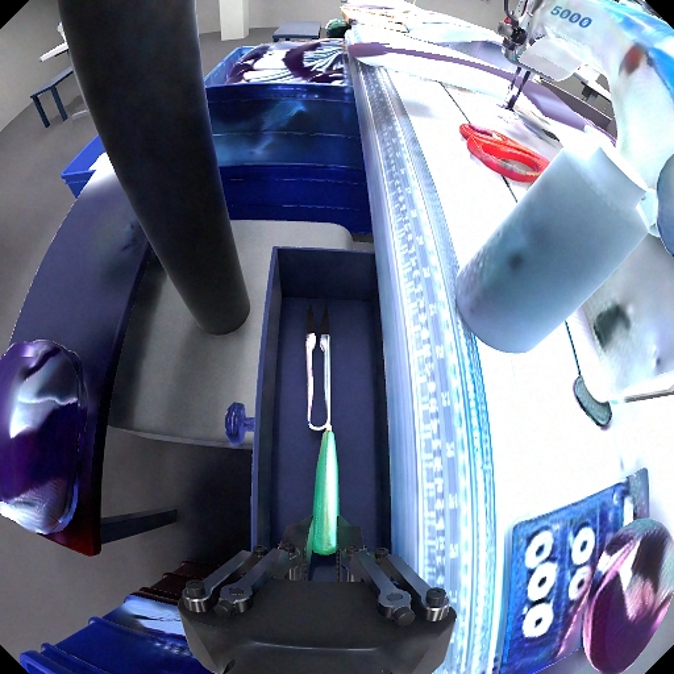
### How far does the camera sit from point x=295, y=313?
28.4 cm.

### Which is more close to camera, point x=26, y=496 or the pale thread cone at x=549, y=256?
The pale thread cone at x=549, y=256.

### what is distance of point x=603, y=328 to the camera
16.2 cm.

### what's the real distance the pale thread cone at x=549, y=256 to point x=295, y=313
22.0 cm.

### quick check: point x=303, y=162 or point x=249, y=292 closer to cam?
Point x=249, y=292.

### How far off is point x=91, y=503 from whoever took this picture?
34.0 cm.

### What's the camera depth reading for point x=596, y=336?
16.7 cm.

